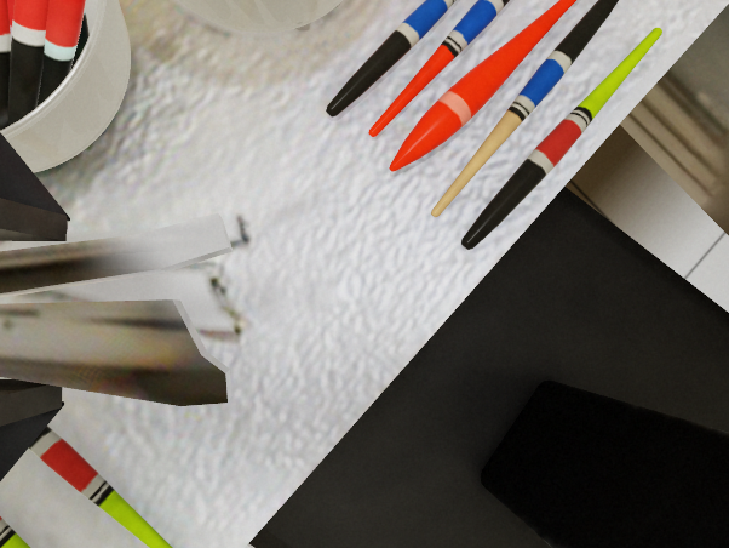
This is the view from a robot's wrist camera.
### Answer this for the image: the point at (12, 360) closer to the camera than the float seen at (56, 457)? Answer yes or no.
yes

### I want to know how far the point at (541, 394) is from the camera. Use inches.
29.5 in

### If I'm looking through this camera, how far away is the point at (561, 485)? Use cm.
59.8 cm

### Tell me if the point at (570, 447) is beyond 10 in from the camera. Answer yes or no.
yes

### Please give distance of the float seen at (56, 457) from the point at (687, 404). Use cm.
76.9 cm

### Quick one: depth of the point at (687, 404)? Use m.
0.801 m

